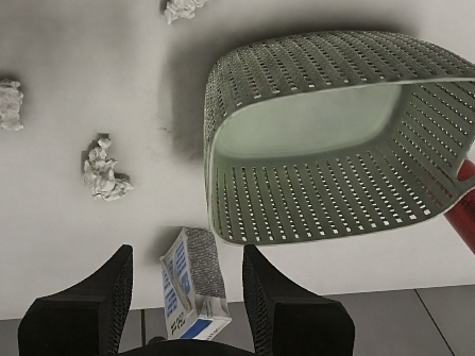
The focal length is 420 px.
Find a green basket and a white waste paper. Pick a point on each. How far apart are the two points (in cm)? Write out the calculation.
Green basket: at (319, 74), depth ≈ 26.7 cm
White waste paper: at (111, 186), depth ≈ 36.5 cm
Gap across the image ≈ 17.1 cm
Depth gap = 36.5 - 26.7 = 9.8 cm
Straight-line distance = √(gap across the image² + depth gap²) = √(17.1² + 9.8²) = 19.7 cm
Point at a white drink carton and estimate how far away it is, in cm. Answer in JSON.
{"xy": [197, 314], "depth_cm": 38.9}
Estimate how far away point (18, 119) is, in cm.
32.9
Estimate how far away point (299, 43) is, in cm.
31.2
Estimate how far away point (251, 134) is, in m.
0.391
